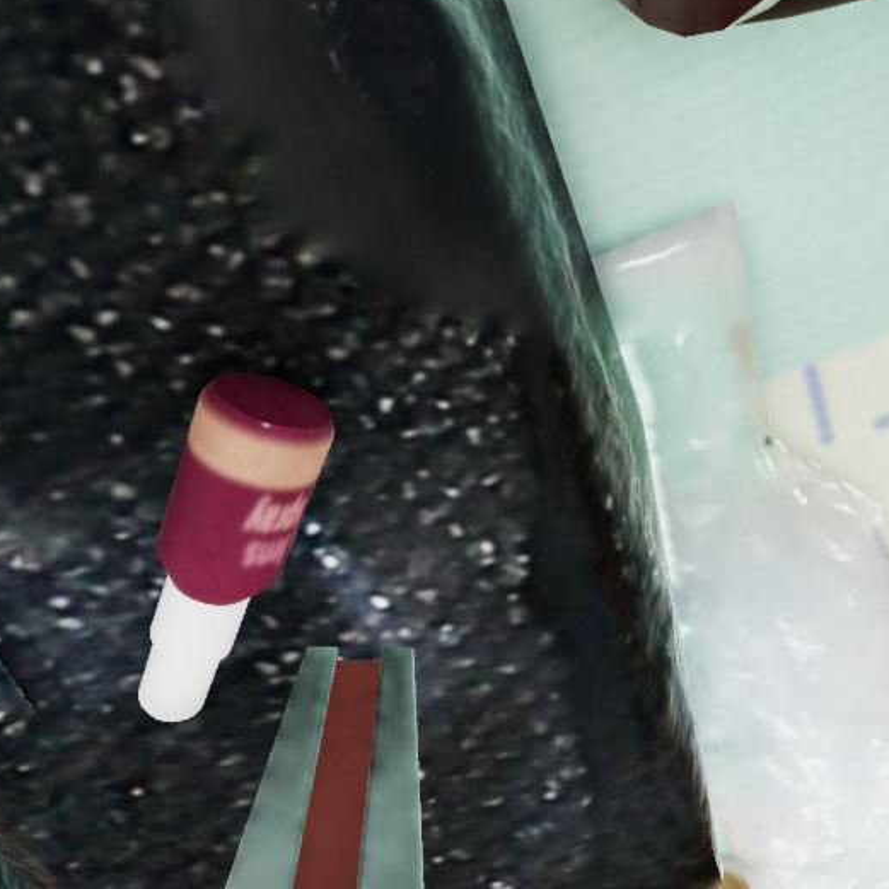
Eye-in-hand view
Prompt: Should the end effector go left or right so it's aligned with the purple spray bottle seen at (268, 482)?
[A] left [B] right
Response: [A] left

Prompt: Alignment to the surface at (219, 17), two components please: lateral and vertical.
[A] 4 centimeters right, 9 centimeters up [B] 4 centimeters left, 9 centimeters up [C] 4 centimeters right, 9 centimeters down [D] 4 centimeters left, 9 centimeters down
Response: [B] 4 centimeters left, 9 centimeters up

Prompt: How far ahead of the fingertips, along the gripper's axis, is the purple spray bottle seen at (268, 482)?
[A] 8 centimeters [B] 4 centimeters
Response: [A] 8 centimeters

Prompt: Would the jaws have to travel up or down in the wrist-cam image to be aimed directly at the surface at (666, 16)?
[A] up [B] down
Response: [A] up

